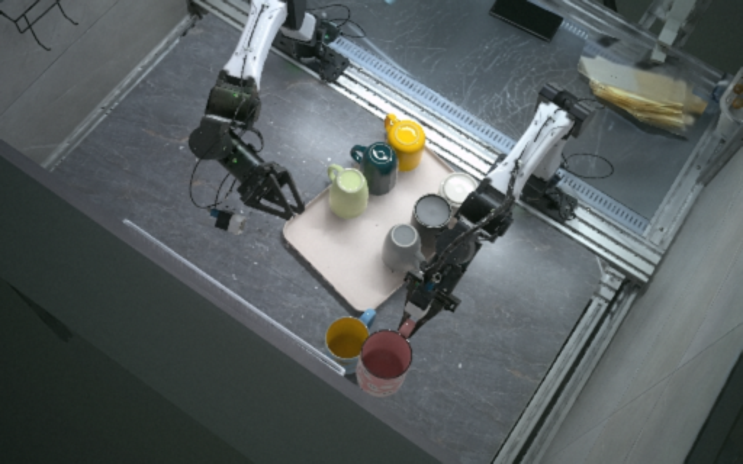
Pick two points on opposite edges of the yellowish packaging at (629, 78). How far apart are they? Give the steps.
Actual size ≈ 31.5 cm
Endpoints: (579, 60), (706, 106)
Size in the image = √((706 − 579)² + (106 − 60)²) = 135 px
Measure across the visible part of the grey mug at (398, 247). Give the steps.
Actual size ≈ 8.0 cm
Endpoints: (382, 247), (420, 247)
Size in the image = 420 − 382 = 38 px
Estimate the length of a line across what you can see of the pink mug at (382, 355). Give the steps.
Actual size ≈ 8.8 cm
Endpoints: (361, 350), (411, 362)
Size in the image = √((411 − 361)² + (362 − 350)²) = 51 px
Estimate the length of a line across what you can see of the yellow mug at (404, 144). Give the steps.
Actual size ≈ 11.9 cm
Endpoints: (404, 120), (404, 172)
Size in the image = 172 − 120 = 52 px
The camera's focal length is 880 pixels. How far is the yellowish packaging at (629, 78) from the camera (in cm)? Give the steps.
Distance = focal length × actual size ÷ size in the image = 880 × 31.5 ÷ 135 = 205.3 cm
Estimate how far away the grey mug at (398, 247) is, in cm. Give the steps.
Distance = focal length × actual size ÷ size in the image = 880 × 8.0 ÷ 38 = 185.3 cm
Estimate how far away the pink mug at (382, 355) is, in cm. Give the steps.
Distance = focal length × actual size ÷ size in the image = 880 × 8.8 ÷ 51 = 151.8 cm
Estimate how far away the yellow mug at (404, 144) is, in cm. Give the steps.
Distance = focal length × actual size ÷ size in the image = 880 × 11.9 ÷ 52 = 201.4 cm
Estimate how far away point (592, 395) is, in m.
1.65
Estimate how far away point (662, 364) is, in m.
1.17
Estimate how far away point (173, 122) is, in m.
1.96
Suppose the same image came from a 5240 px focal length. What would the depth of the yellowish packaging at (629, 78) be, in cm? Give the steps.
Distance = focal length × actual size ÷ size in the image = 5240 × 31.5 ÷ 135 = 1222.7 cm
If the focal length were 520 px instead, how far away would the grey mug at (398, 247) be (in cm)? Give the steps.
Distance = focal length × actual size ÷ size in the image = 520 × 8.0 ÷ 38 = 109.5 cm
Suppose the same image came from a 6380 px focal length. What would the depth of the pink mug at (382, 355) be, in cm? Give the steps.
Distance = focal length × actual size ÷ size in the image = 6380 × 8.8 ÷ 51 = 1100.9 cm
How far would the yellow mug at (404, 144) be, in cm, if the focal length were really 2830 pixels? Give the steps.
Distance = focal length × actual size ÷ size in the image = 2830 × 11.9 ÷ 52 = 647.6 cm
